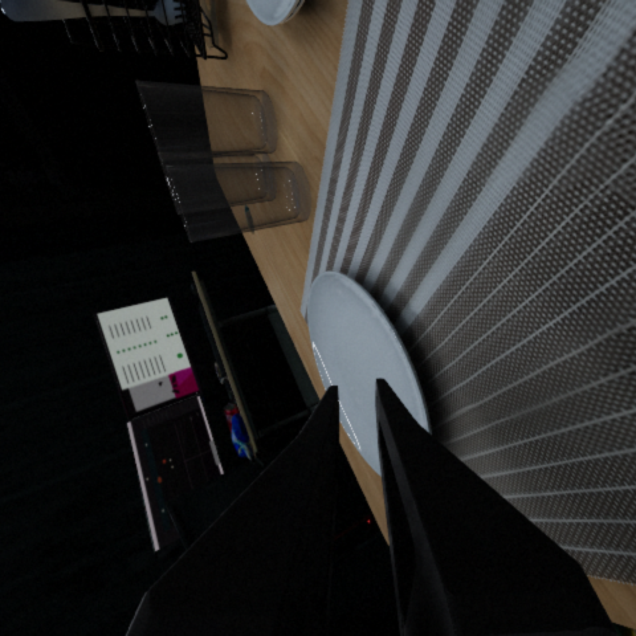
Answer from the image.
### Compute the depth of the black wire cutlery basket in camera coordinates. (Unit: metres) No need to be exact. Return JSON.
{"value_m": 0.38}

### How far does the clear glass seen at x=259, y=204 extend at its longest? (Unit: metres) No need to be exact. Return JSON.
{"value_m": 0.11}

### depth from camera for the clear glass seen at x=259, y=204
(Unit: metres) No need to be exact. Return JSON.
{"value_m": 0.26}

